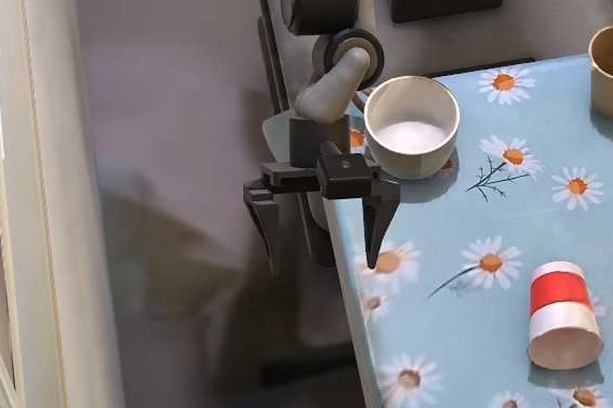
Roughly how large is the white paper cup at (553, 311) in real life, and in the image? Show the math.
True size ≈ 11.1 cm
Edges: (540, 265), (571, 369)
Size in the image = sqrt((571 - 540)^2 + (369 - 265)^2) = 109 px
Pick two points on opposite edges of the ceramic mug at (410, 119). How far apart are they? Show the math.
True size ≈ 11.4 cm
Edges: (395, 77), (431, 174)
Size in the image = sqrt((431 - 395)^2 + (174 - 77)^2) = 103 px
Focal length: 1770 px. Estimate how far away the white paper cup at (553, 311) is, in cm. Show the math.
Distance = focal length * true size / size in the image = 1770 * 11.1 / 109 = 180.2 cm
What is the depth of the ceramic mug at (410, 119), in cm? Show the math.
Distance = focal length * true size / size in the image = 1770 * 11.4 / 103 = 195.9 cm
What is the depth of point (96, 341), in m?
2.008
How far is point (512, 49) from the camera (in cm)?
243.0
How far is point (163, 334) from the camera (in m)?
2.417
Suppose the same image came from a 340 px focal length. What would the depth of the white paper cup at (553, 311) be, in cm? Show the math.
Distance = focal length * true size / size in the image = 340 * 11.1 / 109 = 34.6 cm
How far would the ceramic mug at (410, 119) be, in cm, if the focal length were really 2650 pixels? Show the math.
Distance = focal length * true size / size in the image = 2650 * 11.4 / 103 = 293.3 cm
